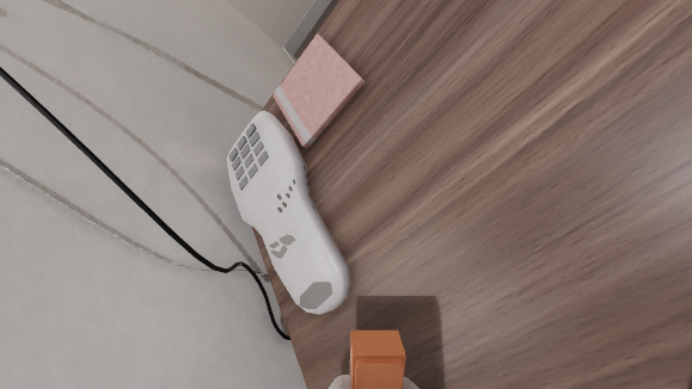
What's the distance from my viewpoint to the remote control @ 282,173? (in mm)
approx. 206 millimeters
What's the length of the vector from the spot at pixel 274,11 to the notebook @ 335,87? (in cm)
approx. 146 centimeters
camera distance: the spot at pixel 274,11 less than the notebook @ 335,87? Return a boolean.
false
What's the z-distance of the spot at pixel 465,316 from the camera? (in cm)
approx. 13 centimeters
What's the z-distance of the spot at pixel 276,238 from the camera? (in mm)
approx. 201 millimeters
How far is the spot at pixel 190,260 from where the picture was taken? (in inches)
approx. 8 inches
